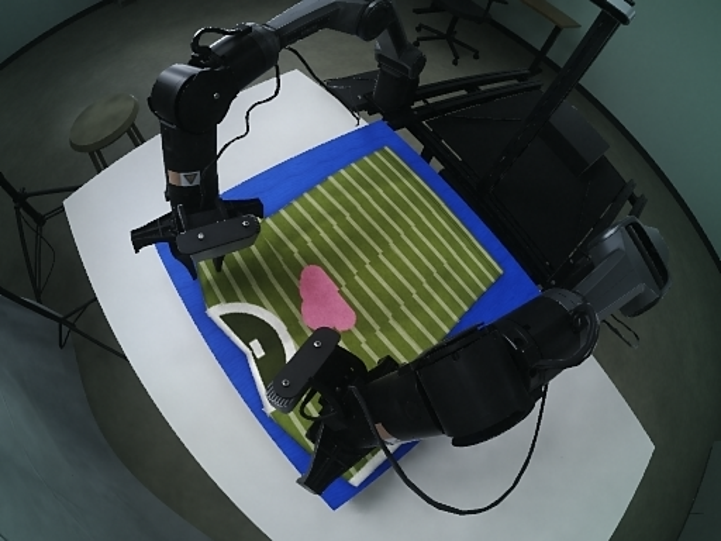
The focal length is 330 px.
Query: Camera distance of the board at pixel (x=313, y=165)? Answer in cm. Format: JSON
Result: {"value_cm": 53.8}
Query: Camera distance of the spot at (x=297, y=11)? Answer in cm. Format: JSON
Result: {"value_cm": 27.1}
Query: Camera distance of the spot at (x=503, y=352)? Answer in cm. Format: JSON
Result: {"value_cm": 17.0}
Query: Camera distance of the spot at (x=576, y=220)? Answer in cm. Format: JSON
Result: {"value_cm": 74.4}
